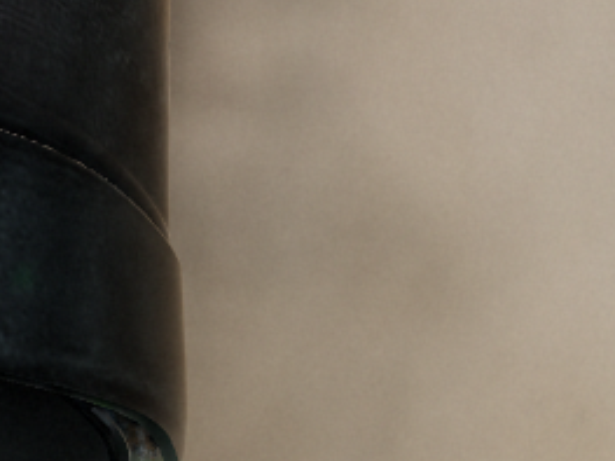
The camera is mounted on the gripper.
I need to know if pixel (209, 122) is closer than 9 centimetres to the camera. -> no
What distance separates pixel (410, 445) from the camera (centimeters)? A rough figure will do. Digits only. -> 17
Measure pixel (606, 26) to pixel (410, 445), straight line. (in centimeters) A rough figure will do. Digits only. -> 13
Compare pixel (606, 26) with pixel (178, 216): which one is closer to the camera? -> pixel (178, 216)
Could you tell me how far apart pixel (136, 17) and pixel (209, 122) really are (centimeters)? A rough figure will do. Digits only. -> 6
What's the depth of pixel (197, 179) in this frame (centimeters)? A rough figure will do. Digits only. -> 13
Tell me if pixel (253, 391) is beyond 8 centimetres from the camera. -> yes
